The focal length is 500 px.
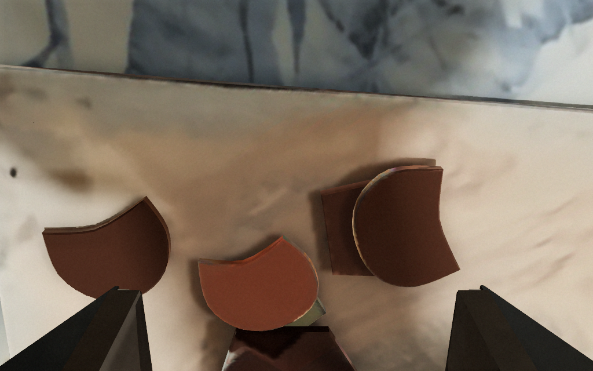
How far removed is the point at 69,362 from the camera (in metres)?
0.082

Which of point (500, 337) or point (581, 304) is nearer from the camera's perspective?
point (500, 337)

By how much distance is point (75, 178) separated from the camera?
0.593 feet

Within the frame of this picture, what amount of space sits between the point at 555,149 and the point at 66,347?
16.6cm

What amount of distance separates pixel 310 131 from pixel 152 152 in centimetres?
5.7

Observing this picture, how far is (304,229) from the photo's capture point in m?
0.189

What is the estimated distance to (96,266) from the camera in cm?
19.0

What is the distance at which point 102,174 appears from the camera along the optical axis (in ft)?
0.592

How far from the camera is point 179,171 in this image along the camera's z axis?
180mm

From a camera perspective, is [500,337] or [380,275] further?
[380,275]

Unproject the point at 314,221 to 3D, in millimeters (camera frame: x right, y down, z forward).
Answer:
(7, 14, 188)

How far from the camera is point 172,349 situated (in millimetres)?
209

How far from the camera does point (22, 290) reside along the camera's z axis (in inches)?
7.79

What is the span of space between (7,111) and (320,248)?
121 mm

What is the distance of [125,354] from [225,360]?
118mm

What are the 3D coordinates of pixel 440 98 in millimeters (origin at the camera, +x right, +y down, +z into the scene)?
(50, -30, 175)
